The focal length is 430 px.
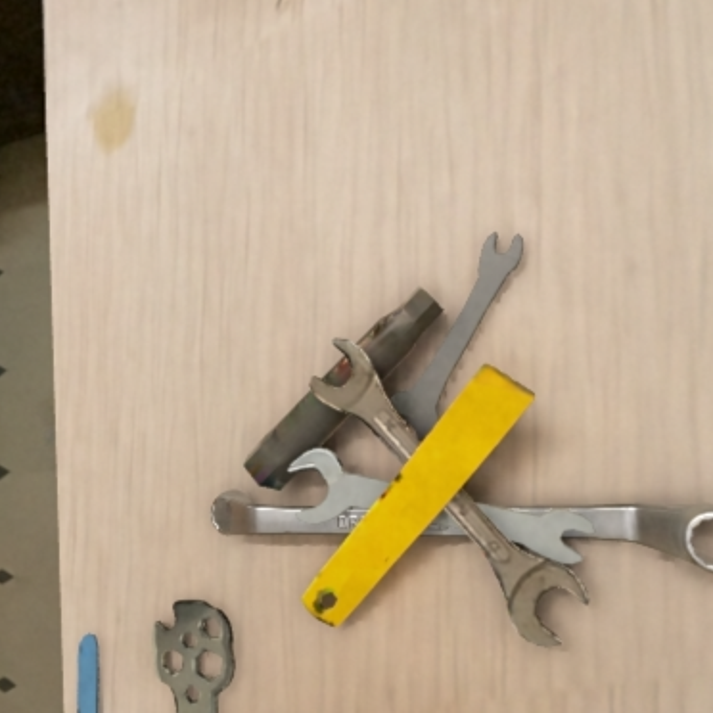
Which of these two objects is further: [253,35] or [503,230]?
[253,35]

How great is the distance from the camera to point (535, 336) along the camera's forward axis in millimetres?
186

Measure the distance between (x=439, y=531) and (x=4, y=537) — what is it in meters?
1.669

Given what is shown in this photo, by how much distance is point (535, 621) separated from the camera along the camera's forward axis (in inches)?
6.45

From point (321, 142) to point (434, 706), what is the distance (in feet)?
0.933

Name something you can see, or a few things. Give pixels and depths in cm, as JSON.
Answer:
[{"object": "rusty open end wrench", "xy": [493, 543], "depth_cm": 17.1}, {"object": "grey long tube spanner", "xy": [280, 445], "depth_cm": 21.1}, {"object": "multi hole flat spanner", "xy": [198, 612], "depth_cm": 24.9}, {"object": "silver ring wrench", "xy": [648, 518], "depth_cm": 15.5}]

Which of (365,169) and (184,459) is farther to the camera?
(184,459)

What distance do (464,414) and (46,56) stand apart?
0.360 meters

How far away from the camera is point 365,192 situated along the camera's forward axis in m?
0.226

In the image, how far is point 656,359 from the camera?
165 millimetres

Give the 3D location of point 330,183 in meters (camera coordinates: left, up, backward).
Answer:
(0.009, 0.091, -0.235)

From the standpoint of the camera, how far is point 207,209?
26.6cm

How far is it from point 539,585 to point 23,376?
1628 millimetres

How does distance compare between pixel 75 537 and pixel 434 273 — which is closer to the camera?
pixel 434 273

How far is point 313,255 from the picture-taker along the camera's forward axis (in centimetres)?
23.7

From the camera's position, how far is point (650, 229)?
0.553 feet

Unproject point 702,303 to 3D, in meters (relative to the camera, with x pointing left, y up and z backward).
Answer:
(-0.147, 0.022, -0.159)

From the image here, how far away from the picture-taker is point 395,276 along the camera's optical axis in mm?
217
